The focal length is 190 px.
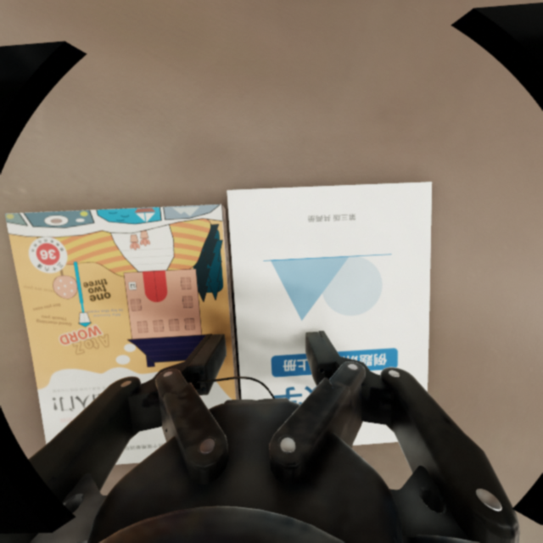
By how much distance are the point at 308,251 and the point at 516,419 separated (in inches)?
11.45

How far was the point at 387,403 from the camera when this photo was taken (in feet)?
0.300

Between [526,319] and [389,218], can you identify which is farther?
[526,319]

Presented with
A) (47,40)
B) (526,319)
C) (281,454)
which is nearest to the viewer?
(281,454)

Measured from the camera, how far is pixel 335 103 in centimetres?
16.8

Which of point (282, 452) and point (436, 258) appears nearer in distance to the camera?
point (282, 452)

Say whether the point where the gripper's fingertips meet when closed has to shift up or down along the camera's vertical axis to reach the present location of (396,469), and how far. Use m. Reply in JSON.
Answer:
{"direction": "down", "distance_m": 0.151}

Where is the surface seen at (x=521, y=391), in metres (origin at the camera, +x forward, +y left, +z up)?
(0.199, -0.262, -0.126)

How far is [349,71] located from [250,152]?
111mm

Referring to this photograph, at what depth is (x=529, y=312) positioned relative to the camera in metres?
0.191

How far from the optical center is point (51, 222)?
6.05 inches

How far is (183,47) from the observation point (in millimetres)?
160

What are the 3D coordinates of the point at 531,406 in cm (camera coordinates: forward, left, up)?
(20.1, -27.5, -14.3)

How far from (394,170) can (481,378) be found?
22.9 centimetres

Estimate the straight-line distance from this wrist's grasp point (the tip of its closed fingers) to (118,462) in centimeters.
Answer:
17.9

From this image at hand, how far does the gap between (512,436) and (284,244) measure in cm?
32.0

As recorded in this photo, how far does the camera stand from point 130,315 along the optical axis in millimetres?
163

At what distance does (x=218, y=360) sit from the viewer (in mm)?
135

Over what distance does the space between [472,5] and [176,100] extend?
270 millimetres

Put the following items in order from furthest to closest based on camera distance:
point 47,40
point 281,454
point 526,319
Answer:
point 526,319 > point 47,40 > point 281,454

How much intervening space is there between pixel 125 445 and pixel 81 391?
128mm

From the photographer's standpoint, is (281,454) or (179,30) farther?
(179,30)

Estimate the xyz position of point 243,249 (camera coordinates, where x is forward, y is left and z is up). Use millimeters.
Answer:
(159, 23, 18)

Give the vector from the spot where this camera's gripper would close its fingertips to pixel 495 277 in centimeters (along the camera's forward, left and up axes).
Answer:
(1.3, -22.6, 5.5)

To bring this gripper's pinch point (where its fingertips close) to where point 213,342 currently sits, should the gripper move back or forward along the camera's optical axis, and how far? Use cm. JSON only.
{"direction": "back", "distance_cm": 2.7}

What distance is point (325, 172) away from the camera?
0.568ft

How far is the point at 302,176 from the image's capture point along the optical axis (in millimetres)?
173
